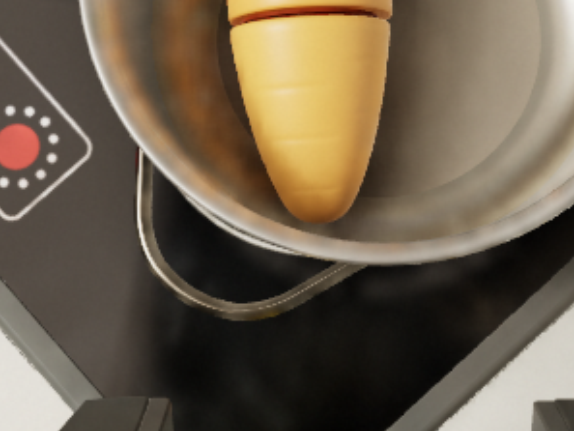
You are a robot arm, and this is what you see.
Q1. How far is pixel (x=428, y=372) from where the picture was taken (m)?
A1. 0.24 m

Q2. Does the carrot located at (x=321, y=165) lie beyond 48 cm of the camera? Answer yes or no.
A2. no

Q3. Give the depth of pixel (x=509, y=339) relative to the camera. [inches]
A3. 9 in

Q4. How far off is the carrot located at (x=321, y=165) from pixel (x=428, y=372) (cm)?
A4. 6 cm

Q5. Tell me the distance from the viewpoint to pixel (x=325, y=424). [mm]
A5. 237 mm

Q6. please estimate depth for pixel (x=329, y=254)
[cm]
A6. 19 cm

